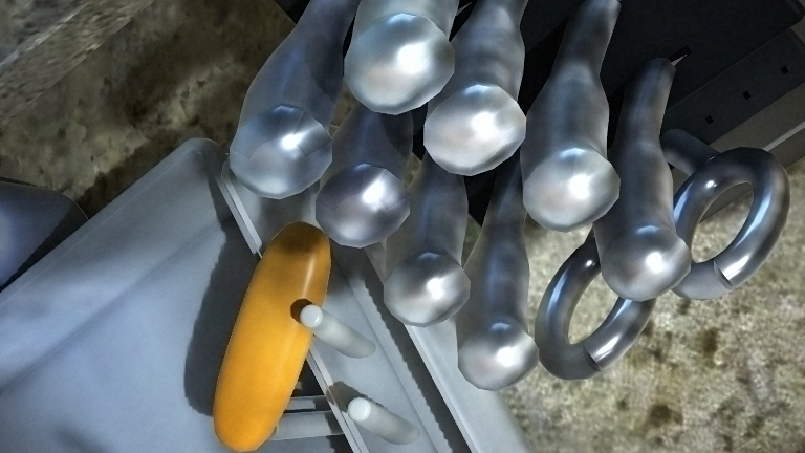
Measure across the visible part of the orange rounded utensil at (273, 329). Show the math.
True size ≈ 9.1 cm
Edges: (234, 449), (309, 223)
Size in the image = √((309 - 234)² + (449 - 223)²) = 238 px
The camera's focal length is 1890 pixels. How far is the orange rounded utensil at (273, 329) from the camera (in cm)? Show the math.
Depth = focal length × true size / size in the image = 1890 × 9.1 / 238 = 72.3 cm
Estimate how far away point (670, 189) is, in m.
0.509
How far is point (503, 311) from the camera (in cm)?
50.6
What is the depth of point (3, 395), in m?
0.887
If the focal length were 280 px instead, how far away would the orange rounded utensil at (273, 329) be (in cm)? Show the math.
Depth = focal length × true size / size in the image = 280 × 9.1 / 238 = 10.7 cm
